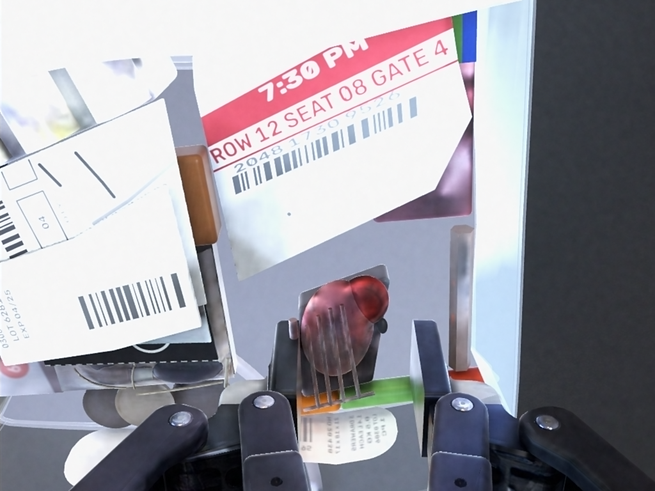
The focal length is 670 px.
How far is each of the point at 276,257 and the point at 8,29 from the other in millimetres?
94

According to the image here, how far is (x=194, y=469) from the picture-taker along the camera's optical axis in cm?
14.8

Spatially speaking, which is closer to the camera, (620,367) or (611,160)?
(611,160)

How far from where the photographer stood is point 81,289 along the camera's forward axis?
0.557 feet

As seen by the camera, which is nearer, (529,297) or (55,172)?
(55,172)

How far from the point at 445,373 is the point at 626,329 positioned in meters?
0.21

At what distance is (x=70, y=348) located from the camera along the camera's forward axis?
0.18 metres

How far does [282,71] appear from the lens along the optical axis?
0.538ft

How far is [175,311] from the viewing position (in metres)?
0.17

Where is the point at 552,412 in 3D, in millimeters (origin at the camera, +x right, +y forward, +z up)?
(51, 152, -38)

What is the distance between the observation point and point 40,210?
0.535ft

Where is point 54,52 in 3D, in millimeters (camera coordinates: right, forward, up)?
(-46, 113, 33)

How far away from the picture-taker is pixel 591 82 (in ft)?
0.94

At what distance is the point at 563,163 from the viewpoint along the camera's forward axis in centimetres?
30.1

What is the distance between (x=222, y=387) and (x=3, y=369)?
0.06m

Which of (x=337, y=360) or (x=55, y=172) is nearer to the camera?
(x=55, y=172)

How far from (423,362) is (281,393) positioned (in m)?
0.04
